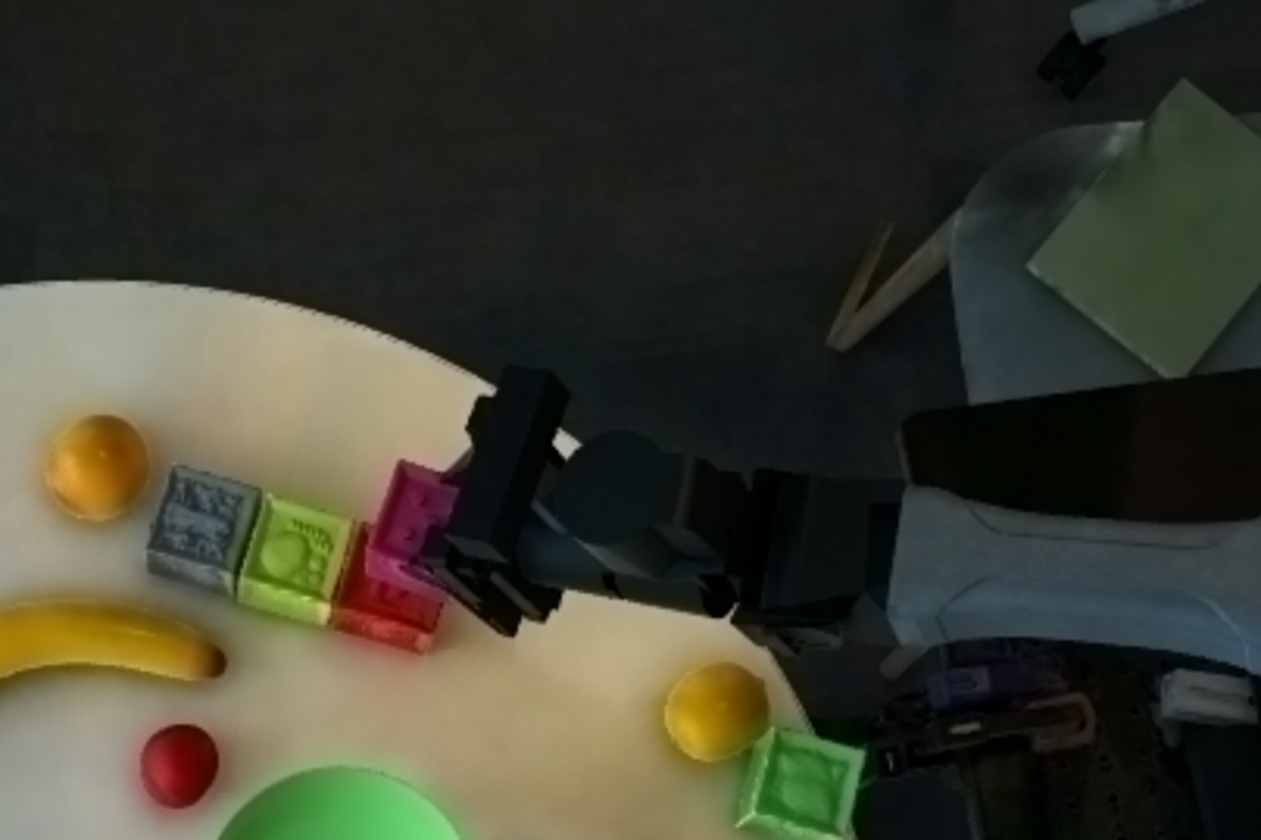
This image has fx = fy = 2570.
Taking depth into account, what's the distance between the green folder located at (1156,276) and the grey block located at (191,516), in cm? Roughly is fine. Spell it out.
one hundred sixteen centimetres
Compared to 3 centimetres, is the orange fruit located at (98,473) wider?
yes
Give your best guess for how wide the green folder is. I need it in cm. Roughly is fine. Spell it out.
seventeen centimetres
